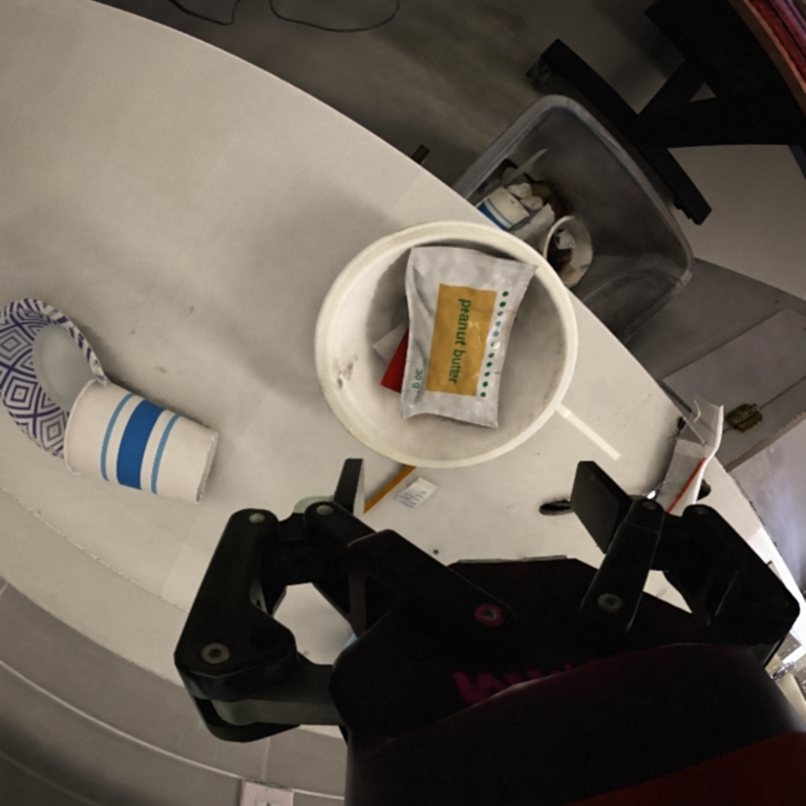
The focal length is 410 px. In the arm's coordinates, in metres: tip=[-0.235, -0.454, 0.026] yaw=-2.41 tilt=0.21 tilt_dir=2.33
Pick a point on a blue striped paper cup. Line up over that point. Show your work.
Blue striped paper cup: at (152, 433)
Going straight down, the gripper lands at: (445, 376)
Gap right in the image ≈ -0.211 m
Gap up in the image ≈ -0.050 m
Image right, in the arm's axes = (cos(yaw), sin(yaw)) = (cos(-2.41), sin(-2.41)) = (-0.744, -0.668)
Image up, in the arm's axes = (-sin(yaw), cos(yaw)) = (0.668, -0.744)
Move = gap right × image right + gap up × image up = -0.211 × (-0.744, -0.668) + (-0.050) × (0.668, -0.744) = (0.124, 0.178) m
New position = tip + move = (-0.235, -0.454) + (0.124, 0.178) = (-0.111, -0.276) m
Length of the move = √(0.124² + 0.178²) = 0.217 m
Lined up before moving (within 0.02 m)? 0.217 ≥ 0.02, so no
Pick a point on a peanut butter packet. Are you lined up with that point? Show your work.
Peanut butter packet: at (454, 291)
Going straight down, the gripper lands at: (445, 376)
Gap right in the image ≈ 0.000 m
Gap up in the image ≈ 0.055 m
Image right, in the arm's axes = (cos(yaw), sin(yaw)) = (cos(-2.41), sin(-2.41)) = (-0.744, -0.668)
Image up, in the arm's axes = (-sin(yaw), cos(yaw)) = (0.668, -0.744)
Move = gap right × image right + gap up × image up = 0.000 × (-0.744, -0.668) + 0.055 × (0.668, -0.744) = (0.037, -0.041) m
New position = tip + move = (-0.235, -0.454) + (0.037, -0.041) = (-0.198, -0.495) m
Length of the move = √(0.037² + (-0.041)²) = 0.055 m
Lined up (within 0.02 m)? 0.055 ≥ 0.02, so no
